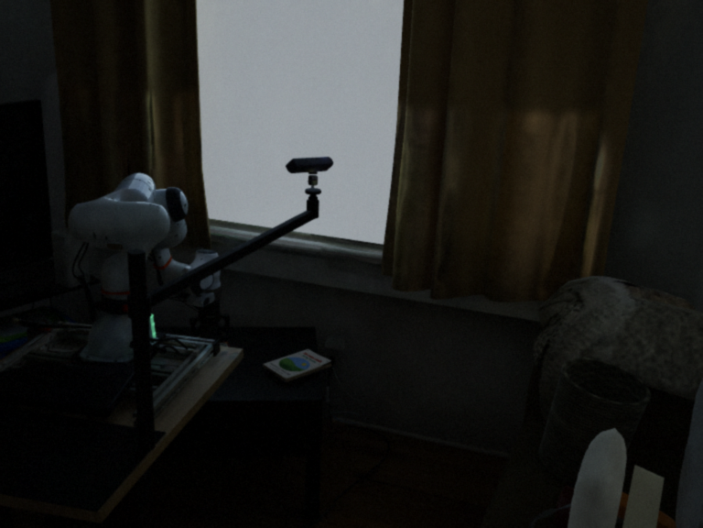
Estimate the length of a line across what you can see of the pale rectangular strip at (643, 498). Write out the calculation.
Real size ≈ 6.5 cm
Endpoints: (629, 496), (659, 502)
Apparent size = sqrt((659 - 629)^2 + (502 - 496)^2) = 31 px
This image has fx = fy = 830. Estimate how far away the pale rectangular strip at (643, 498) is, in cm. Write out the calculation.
Depth = focal length * real size / apparent size = 830 * 6.5 / 31 = 174.0 cm
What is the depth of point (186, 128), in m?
3.041
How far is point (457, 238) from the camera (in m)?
2.683
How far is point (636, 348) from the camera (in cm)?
237.0
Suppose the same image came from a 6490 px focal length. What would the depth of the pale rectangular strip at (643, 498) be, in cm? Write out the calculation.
Depth = focal length * real size / apparent size = 6490 * 6.5 / 31 = 1360.8 cm
